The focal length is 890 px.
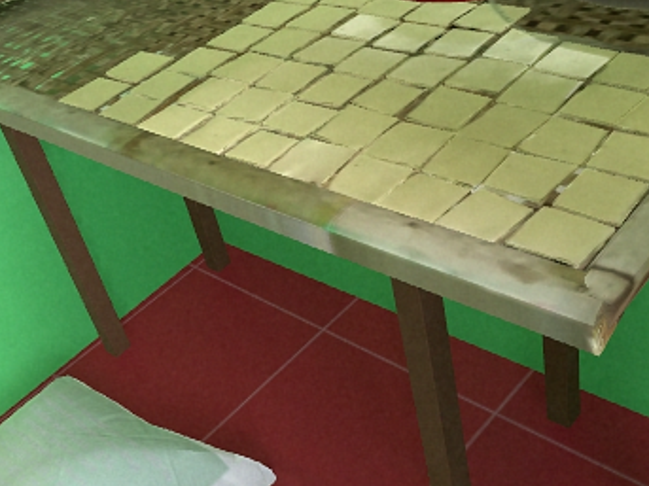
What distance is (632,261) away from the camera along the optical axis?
1.568 ft

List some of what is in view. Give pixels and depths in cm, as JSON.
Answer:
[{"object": "dough square", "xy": [619, 72], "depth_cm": 64.6}, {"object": "pale yellow dough squares", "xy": [356, 127], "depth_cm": 65.9}]

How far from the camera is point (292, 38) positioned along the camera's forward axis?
80.5 cm

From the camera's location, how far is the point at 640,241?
1.604ft

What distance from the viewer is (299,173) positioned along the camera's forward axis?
2.052 ft

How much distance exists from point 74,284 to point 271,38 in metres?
1.031

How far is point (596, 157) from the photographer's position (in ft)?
1.873

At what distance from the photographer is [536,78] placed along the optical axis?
26.16 inches

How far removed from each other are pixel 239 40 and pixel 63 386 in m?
0.919

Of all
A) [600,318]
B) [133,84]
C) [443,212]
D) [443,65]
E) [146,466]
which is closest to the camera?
[600,318]

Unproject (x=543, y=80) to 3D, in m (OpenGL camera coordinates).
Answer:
(0.160, 0.119, -0.660)

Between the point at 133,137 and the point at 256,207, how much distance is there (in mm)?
156

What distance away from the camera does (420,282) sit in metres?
0.526

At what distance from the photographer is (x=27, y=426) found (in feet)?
4.638

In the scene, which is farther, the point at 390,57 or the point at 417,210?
the point at 390,57

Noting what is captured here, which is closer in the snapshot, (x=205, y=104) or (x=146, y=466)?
(x=205, y=104)

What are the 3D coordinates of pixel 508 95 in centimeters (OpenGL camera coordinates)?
(13.3, 10.7, -65.3)

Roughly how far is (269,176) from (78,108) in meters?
0.241
